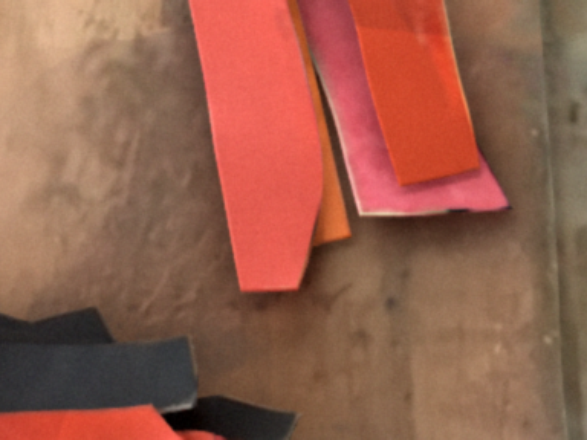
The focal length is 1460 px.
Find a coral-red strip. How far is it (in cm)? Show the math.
Location: (245, 34)
Endpoints: (214, 150), (319, 132)
Size in pixels = √((319 − 214)² + (150 − 132)²) = 107 px
Physical size ≈ 3.8 cm
Depth = focal length × physical size / size in pixels = 1460 × 3.8 / 107 = 51.9 cm
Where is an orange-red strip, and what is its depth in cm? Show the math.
Location: (424, 80)
Endpoints: (371, 94), (459, 75)
Size in pixels = √((459 − 371)² + (94 − 75)²) = 90 px
Physical size ≈ 3.3 cm
Depth = focal length × physical size / size in pixels = 1460 × 3.3 / 90 = 53.5 cm
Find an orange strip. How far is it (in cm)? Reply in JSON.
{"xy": [330, 232], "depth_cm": 49.4}
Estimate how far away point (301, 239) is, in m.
0.488
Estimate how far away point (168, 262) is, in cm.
49.0
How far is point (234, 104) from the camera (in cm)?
51.1
